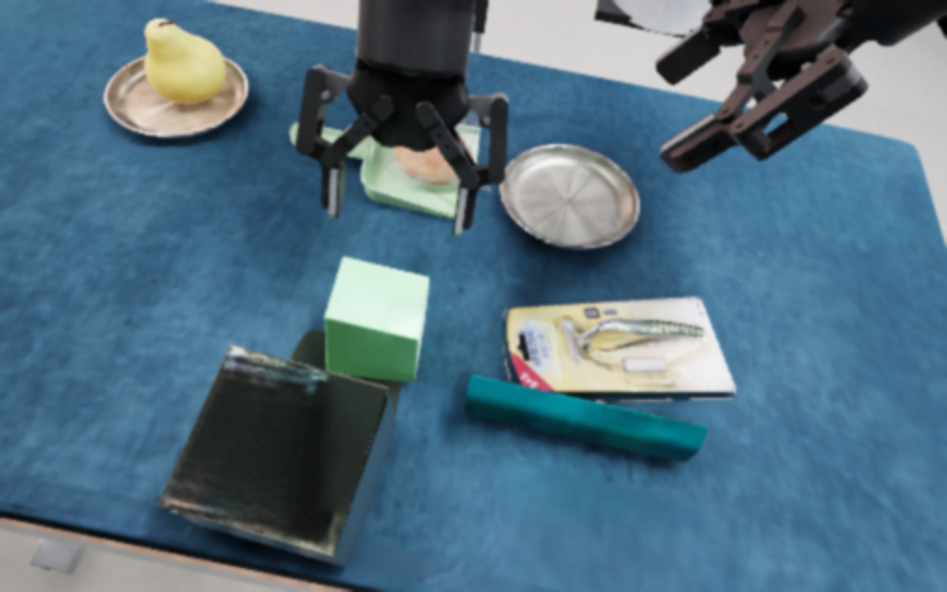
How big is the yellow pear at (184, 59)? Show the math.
True size: about 6.7 cm
Edges: (184, 31), (184, 103)
Size in the image = 103 - 31 = 72 px
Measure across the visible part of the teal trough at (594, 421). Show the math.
True size: about 17.0 cm
Edges: (468, 394), (700, 445)
Size in the image = sqrt((700 - 468)^2 + (445 - 394)^2) = 238 px
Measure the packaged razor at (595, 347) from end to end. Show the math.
True size: about 18.4 cm
Edges: (509, 347), (719, 347)
Size in the image = 719 - 509 = 210 px
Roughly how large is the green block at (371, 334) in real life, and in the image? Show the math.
True size: about 9.0 cm
Edges: (365, 377), (383, 266)
Size in the image = sqrt((383 - 365)^2 + (377 - 266)^2) = 112 px
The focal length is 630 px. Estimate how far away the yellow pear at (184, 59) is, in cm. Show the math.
Depth = focal length * true size / size in the image = 630 * 6.7 / 72 = 58.6 cm
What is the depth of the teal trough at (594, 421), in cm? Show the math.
Depth = focal length * true size / size in the image = 630 * 17.0 / 238 = 45.0 cm
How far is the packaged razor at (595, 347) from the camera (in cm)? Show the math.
Depth = focal length * true size / size in the image = 630 * 18.4 / 210 = 55.2 cm
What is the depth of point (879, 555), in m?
0.462
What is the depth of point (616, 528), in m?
0.455
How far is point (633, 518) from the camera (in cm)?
46.0
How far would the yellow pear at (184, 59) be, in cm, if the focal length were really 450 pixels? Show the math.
Depth = focal length * true size / size in the image = 450 * 6.7 / 72 = 41.9 cm
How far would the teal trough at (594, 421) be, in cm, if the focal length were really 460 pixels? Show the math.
Depth = focal length * true size / size in the image = 460 * 17.0 / 238 = 32.9 cm
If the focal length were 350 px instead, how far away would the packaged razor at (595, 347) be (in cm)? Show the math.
Depth = focal length * true size / size in the image = 350 * 18.4 / 210 = 30.7 cm
